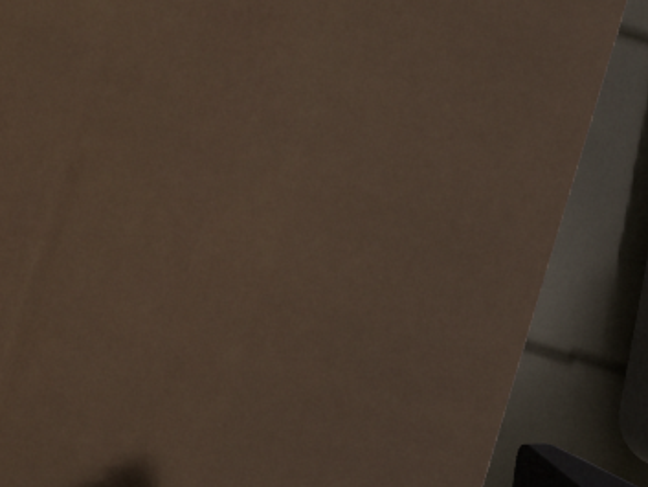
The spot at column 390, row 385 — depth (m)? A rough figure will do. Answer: 0.19
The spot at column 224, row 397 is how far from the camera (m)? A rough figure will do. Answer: 0.19
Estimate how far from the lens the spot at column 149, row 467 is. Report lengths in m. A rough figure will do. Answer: 0.19
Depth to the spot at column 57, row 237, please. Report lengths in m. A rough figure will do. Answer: 0.18
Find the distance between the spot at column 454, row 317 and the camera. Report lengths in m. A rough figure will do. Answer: 0.19
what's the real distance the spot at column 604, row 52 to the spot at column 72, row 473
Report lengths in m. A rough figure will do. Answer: 0.11
